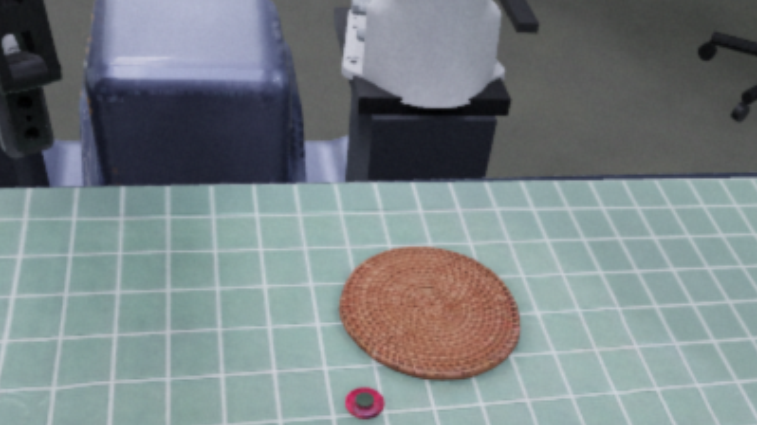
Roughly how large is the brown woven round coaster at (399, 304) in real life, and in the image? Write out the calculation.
Physical size ≈ 15.2 cm
Edge pixels: (339, 314), (519, 314)
Size in pixels = 519 − 339 = 180 px
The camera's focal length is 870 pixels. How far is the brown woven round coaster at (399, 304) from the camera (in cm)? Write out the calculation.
Depth = focal length × physical size / size in pixels = 870 × 15.2 / 180 = 73.5 cm
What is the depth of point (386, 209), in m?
0.825
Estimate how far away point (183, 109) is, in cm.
90.8
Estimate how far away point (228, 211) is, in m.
0.788
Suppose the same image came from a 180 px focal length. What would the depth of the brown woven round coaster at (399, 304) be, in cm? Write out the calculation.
Depth = focal length × physical size / size in pixels = 180 × 15.2 / 180 = 15.2 cm
